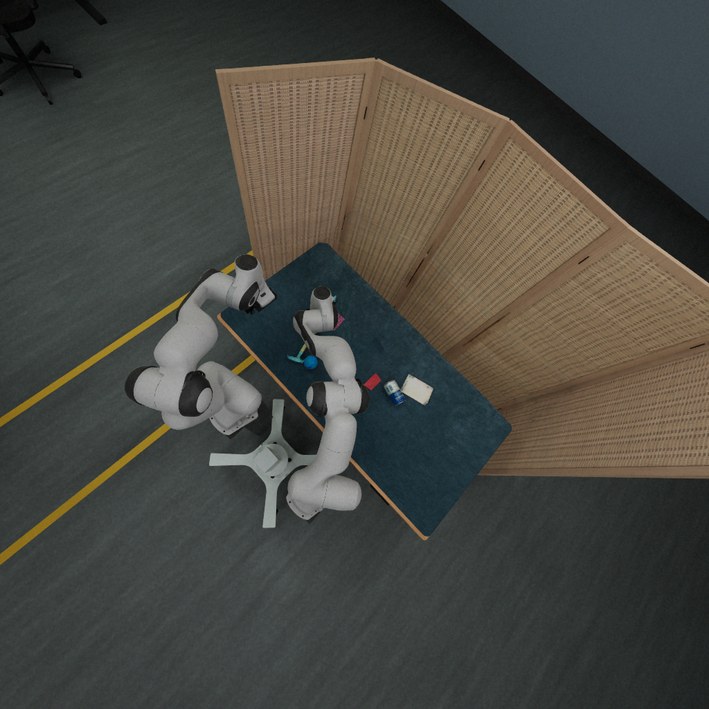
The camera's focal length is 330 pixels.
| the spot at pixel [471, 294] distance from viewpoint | 1.7 meters |
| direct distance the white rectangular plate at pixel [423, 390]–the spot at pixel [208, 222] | 2.1 meters |
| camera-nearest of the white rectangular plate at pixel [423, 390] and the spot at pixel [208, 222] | the white rectangular plate at pixel [423, 390] |
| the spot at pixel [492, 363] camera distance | 2.0 meters |
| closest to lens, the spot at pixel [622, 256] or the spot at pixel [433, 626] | the spot at pixel [622, 256] |
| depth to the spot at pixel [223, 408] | 1.4 meters |
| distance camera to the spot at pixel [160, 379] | 0.8 meters |
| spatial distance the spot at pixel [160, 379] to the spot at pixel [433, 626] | 2.2 meters |
